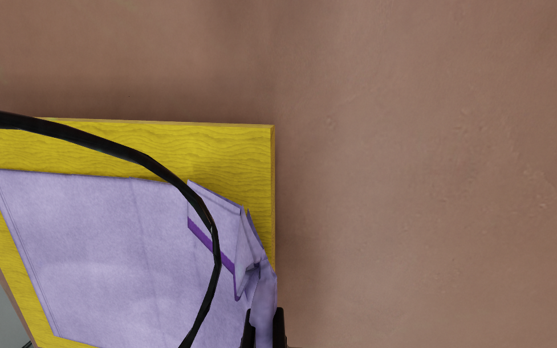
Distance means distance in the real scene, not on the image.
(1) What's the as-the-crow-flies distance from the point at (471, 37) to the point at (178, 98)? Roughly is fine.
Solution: About 32 centimetres apart.
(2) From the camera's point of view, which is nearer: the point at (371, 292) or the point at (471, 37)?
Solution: Pretty sure it's the point at (471, 37).
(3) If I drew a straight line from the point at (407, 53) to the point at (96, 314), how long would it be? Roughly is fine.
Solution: Close to 54 centimetres.
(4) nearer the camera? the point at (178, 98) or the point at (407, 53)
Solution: The point at (407, 53), I think.
